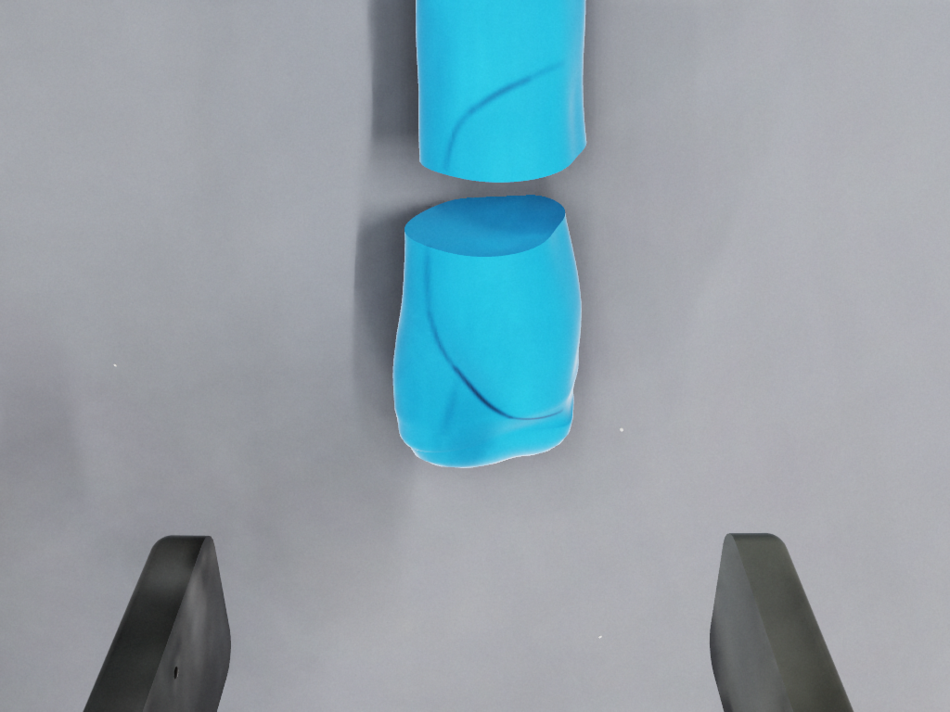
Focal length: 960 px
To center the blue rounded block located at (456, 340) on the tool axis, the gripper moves 0.2cm left and 0.8cm up.
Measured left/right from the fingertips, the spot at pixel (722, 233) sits 4.5cm right.
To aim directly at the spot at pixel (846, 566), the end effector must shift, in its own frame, down.
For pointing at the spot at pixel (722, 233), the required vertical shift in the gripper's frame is up.
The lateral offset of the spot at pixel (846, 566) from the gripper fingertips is 8.3cm right.
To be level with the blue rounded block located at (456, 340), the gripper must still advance 4.3cm.
